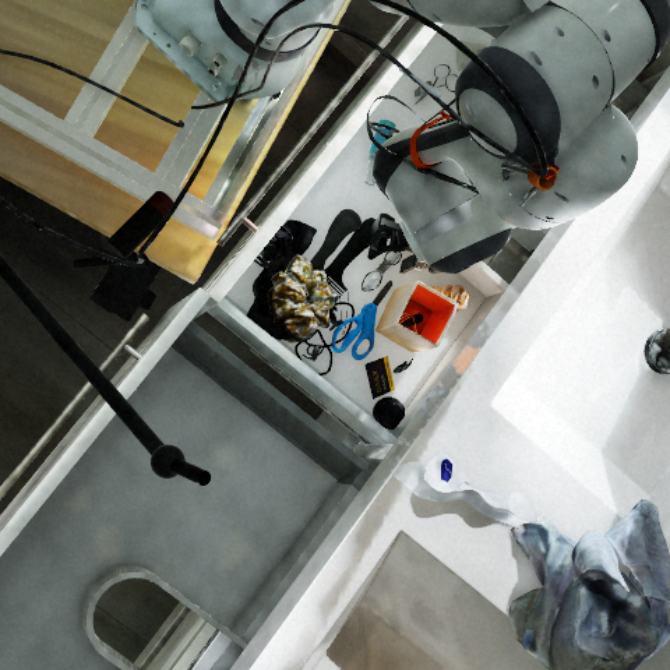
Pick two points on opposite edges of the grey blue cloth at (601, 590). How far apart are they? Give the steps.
True span ≈ 21.0 cm
Edges: (511, 604), (668, 580)
Span in the image = √((668 - 511)² + (604 - 580)²) = 159 px
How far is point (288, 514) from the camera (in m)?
1.631
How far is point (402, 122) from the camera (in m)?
1.729
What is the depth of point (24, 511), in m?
1.332
